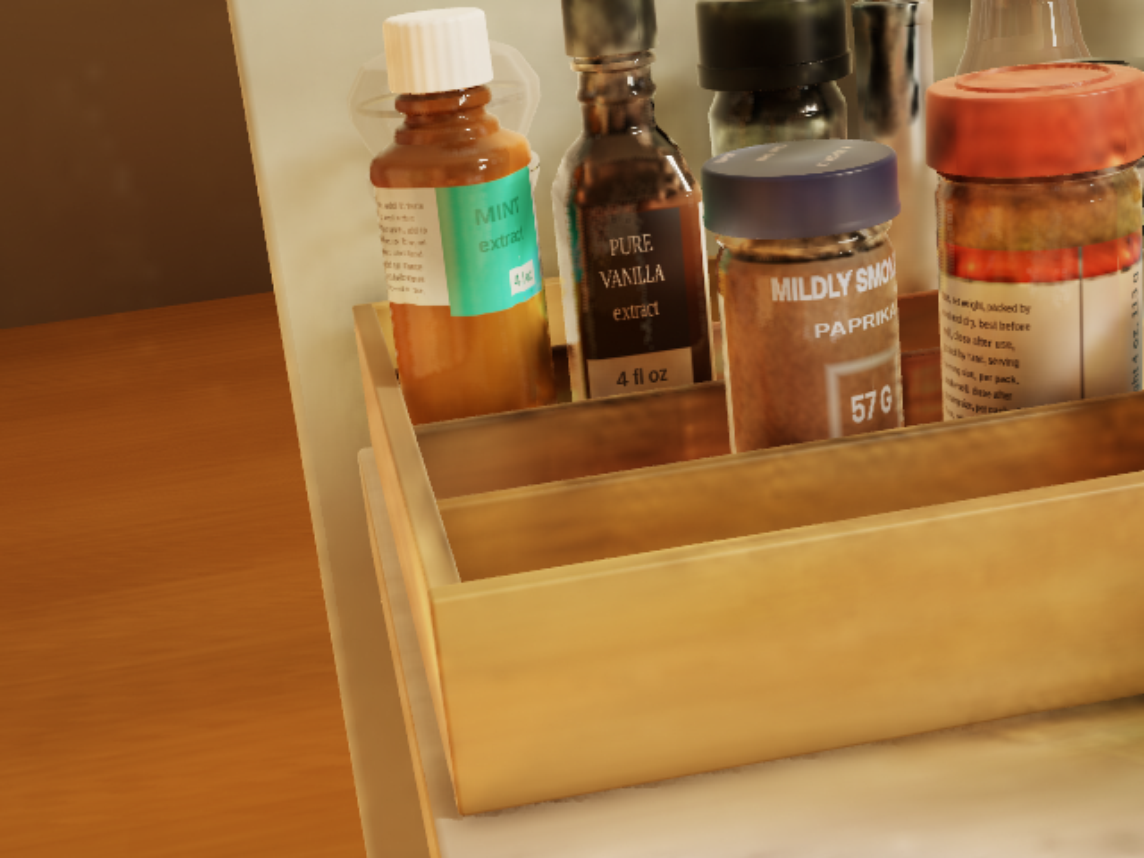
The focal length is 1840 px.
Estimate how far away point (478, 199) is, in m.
0.501
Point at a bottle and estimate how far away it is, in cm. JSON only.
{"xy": [471, 329], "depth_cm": 51.2}
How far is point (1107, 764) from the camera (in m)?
0.388
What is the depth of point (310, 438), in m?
0.648
